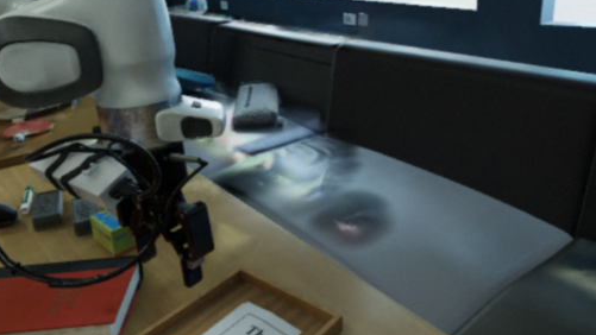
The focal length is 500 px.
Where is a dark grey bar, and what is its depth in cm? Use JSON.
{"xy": [44, 202], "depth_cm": 104.7}
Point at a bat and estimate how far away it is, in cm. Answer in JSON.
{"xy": [24, 127], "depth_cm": 156.0}
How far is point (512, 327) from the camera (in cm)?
111.0
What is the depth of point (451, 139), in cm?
181.0
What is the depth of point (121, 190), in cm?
43.3
